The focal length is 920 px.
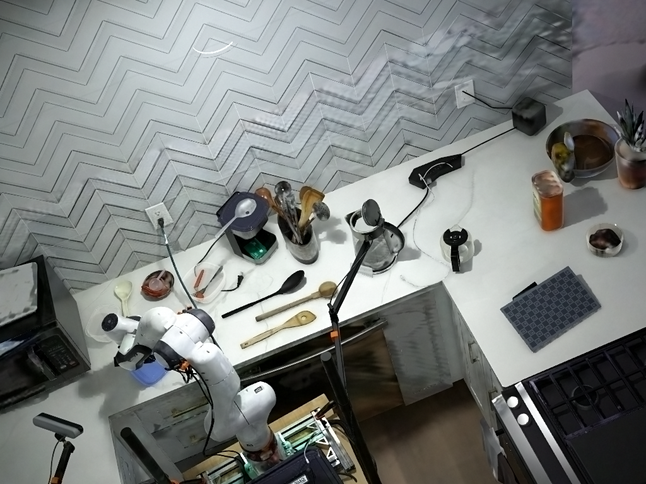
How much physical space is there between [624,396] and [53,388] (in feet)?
6.819

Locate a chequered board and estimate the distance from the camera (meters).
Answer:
(564, 297), 3.228 meters

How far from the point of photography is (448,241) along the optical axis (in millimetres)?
3417

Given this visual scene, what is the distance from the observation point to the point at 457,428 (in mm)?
4041

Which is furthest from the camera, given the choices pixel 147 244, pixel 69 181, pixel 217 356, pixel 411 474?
pixel 411 474

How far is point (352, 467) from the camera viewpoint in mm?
3222

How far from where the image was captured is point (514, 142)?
3785 mm

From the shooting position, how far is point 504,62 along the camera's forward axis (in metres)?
3.626

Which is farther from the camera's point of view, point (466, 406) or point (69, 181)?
point (466, 406)

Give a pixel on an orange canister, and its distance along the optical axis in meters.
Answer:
[552, 191], 3.322 meters

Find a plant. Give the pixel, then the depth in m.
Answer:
(633, 138), 3.375 m

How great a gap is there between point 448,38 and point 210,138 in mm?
970

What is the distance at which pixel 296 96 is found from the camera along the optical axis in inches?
134.36

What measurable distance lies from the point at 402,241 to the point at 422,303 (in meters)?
0.278

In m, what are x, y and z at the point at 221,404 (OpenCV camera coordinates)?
(-0.326, 0.522, 2.929)

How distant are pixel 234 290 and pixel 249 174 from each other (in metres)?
0.464

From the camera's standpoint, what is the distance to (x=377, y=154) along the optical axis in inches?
148.06

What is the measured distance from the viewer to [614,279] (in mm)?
3273

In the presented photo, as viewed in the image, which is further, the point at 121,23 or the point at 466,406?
the point at 466,406

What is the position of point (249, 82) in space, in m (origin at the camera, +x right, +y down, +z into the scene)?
(-0.265, -0.576, 3.296)
